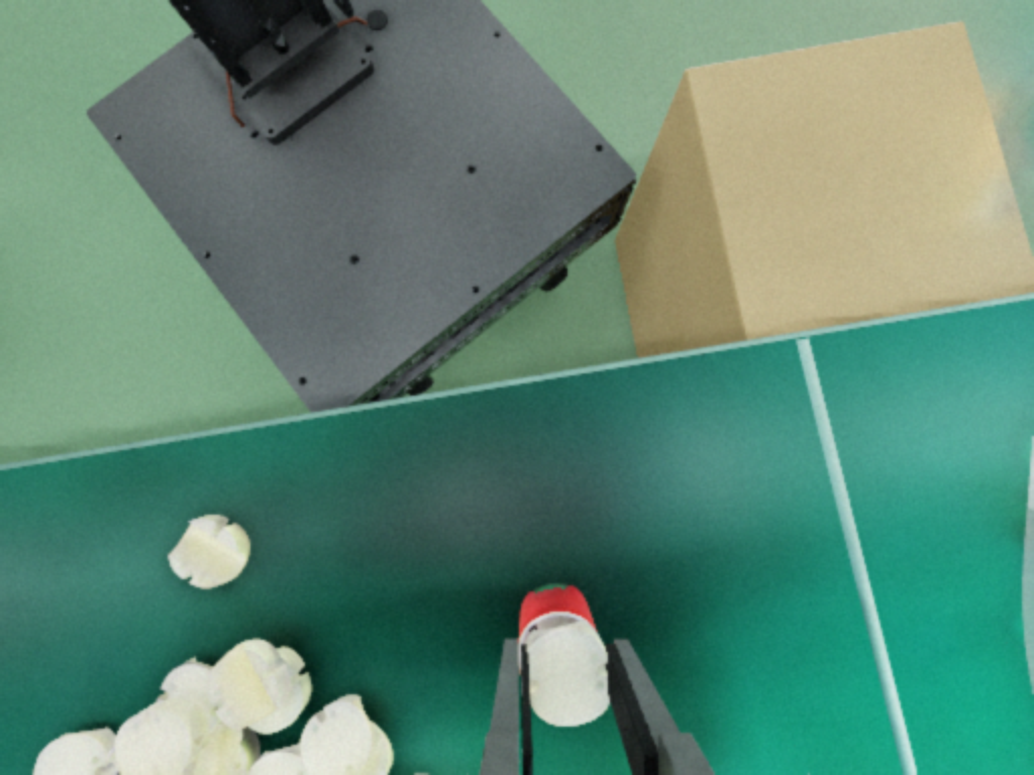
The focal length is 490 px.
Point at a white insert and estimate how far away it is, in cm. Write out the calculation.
Position in the image: (574, 648)
Edges: (564, 625), (572, 726)
Size in pixels = √((572 - 564)² + (726 - 625)²) = 101 px
Real size ≈ 2.9 cm
Depth = focal length × real size / size in pixels = 490 × 2.9 / 101 = 14.1 cm
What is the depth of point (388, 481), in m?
0.201
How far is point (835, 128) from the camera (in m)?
0.525
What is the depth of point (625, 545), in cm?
19.5
